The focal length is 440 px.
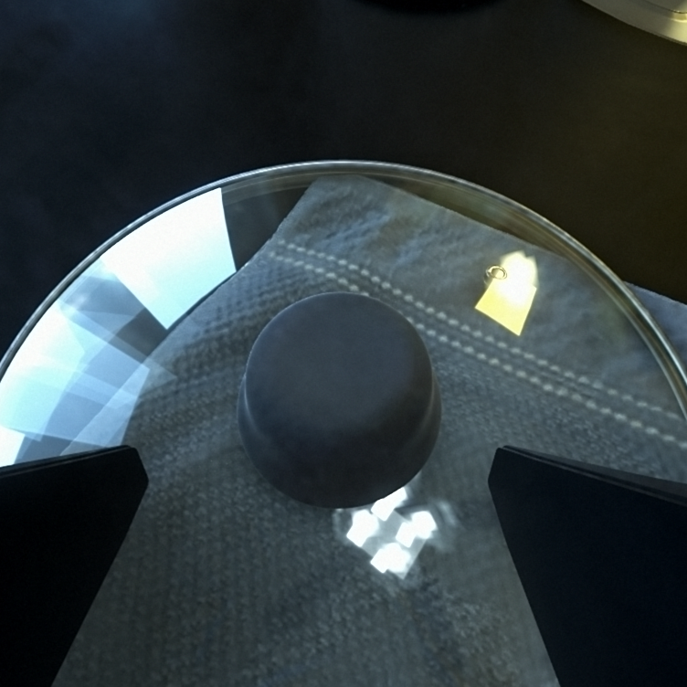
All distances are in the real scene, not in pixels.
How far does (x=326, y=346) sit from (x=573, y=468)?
68mm

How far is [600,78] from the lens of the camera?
0.275 metres

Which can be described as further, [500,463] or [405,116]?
[405,116]

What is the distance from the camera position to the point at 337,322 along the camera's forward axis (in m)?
0.121

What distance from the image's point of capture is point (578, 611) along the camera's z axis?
61mm

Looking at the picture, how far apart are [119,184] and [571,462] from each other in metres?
0.247

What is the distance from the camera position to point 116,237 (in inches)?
7.80

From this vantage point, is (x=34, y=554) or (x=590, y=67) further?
(x=590, y=67)

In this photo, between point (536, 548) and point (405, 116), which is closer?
point (536, 548)

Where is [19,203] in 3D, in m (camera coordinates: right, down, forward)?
(-0.166, -0.072, 0.227)

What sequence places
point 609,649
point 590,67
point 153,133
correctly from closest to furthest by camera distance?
1. point 609,649
2. point 153,133
3. point 590,67

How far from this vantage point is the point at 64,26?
30.0cm

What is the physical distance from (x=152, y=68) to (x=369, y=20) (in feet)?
0.489

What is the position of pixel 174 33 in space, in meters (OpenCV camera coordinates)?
(-0.113, -0.208, 0.296)

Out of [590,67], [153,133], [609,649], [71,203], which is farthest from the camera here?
[590,67]

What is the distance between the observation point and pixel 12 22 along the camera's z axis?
0.991 ft

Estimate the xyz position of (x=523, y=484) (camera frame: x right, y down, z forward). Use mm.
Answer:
(32, 25, 77)

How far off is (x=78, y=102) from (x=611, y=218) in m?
0.307

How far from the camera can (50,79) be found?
27.4cm

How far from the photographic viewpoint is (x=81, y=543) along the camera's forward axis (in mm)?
74

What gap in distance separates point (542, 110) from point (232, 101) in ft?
0.604

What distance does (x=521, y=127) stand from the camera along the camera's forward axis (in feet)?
0.833

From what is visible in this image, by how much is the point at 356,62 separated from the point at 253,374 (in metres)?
0.252
